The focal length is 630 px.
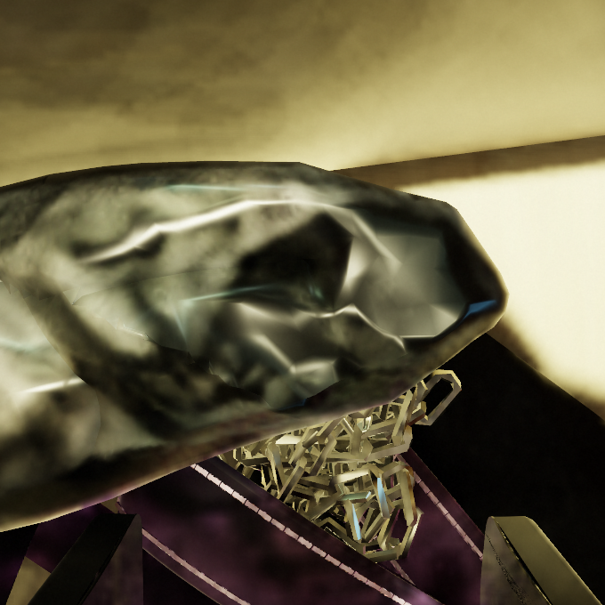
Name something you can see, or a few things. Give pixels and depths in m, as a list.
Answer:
- long shiny bag (317,278): 0.096 m

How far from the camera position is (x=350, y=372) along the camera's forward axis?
0.315 feet

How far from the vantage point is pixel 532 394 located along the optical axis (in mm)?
164

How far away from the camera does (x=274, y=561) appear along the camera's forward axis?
12.2 centimetres

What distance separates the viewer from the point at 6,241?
9.2 cm

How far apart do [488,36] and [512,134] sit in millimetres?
86

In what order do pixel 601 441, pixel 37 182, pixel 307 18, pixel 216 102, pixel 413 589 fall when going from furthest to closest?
pixel 601 441 > pixel 413 589 > pixel 37 182 > pixel 216 102 > pixel 307 18

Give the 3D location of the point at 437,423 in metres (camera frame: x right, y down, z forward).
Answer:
(0.035, 0.032, 0.164)

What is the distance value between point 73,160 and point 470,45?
0.218 ft

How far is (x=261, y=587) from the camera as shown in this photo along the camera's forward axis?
4.82 inches

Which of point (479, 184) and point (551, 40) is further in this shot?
point (479, 184)

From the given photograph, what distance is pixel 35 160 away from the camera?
0.10m

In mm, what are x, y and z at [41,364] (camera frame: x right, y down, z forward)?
(-37, 9, 91)

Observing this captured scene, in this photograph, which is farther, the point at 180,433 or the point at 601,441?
the point at 601,441

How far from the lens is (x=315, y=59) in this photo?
61mm

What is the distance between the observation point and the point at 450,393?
0.481 feet

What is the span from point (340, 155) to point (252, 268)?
0.05 meters

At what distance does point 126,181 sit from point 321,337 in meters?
0.04
